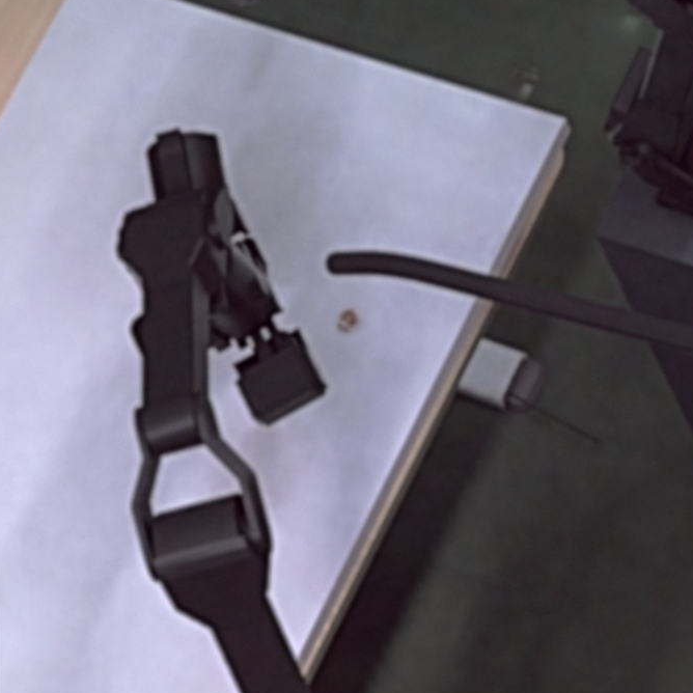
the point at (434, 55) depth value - 3.25 metres
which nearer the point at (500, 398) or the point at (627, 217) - the point at (627, 217)
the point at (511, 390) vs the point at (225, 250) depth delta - 0.89 metres
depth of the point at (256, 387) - 2.24 metres
